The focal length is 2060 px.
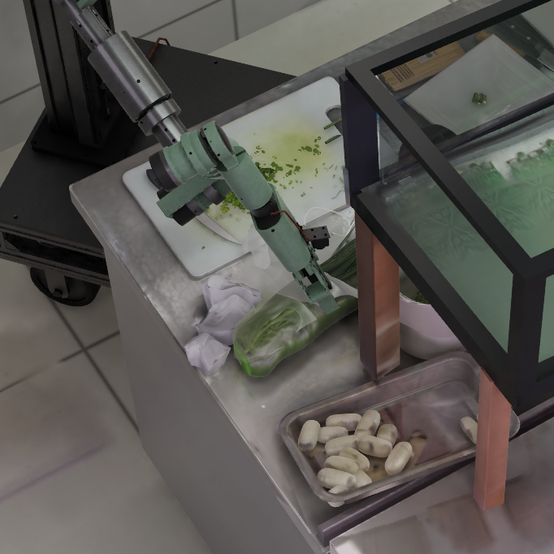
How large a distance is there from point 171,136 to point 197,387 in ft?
1.50

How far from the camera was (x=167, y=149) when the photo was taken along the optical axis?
2.79 m

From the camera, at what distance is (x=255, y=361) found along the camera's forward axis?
10.176 ft

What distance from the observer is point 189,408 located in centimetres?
345.2

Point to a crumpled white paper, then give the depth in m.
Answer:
(210, 331), 3.157 m

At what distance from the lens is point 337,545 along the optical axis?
2909mm

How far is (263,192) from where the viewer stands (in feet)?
9.31

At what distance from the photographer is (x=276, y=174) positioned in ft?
11.05

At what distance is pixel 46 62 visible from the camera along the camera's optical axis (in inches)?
156.36

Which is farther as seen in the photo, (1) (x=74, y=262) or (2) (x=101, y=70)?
(1) (x=74, y=262)

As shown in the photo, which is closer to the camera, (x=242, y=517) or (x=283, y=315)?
(x=283, y=315)

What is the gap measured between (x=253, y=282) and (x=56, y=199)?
0.92 m

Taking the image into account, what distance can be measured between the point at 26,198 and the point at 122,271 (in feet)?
2.67

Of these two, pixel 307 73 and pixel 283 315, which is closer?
pixel 283 315

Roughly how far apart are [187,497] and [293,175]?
76.1 centimetres

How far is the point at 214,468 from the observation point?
3497mm

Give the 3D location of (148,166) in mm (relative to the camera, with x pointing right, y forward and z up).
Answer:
(-211, 3390, 181)

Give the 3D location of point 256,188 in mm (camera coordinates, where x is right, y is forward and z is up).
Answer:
(-28, 2828, 121)
